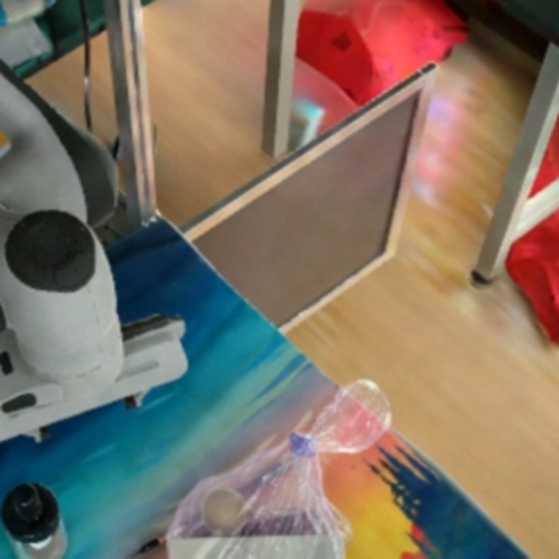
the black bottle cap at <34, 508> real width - 7 cm
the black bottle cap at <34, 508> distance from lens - 129 cm
